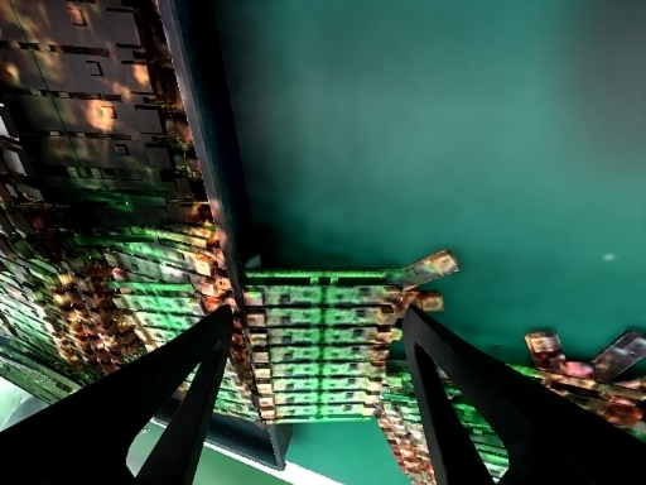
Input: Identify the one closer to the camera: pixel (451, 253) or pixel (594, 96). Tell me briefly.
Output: Pixel (594, 96) is the nearer one.
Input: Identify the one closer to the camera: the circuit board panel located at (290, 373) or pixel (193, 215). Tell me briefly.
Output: Pixel (193, 215) is the nearer one.
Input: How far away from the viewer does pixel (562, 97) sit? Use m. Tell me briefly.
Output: Somewhere near 0.07 meters.
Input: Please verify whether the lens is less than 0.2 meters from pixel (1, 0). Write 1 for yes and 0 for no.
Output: 1
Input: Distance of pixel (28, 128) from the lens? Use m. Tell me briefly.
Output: Pixel (28, 128) sits about 0.09 meters away.
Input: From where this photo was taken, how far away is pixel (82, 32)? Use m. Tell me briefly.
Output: Roughly 0.08 meters.
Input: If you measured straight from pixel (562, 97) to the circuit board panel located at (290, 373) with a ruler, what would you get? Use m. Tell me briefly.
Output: Straight line: 0.14 meters.
